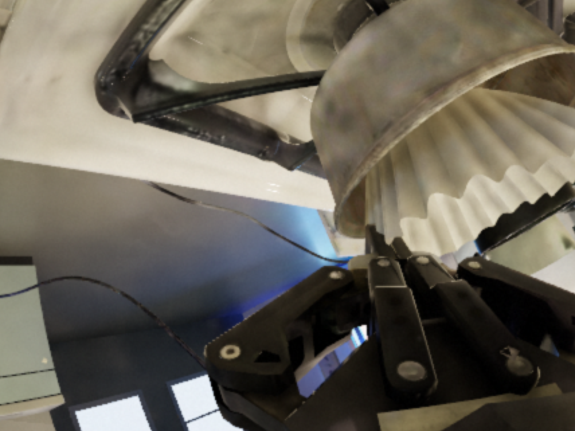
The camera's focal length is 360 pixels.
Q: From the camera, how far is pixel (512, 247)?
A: About 58.7 centimeters
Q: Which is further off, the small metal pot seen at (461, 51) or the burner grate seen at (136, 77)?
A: The burner grate
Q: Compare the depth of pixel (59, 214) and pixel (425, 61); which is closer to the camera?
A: Pixel (425, 61)
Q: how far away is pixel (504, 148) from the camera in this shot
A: About 11.4 centimeters
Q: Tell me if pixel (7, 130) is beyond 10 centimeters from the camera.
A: Yes
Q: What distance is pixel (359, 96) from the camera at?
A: About 13.0 centimeters
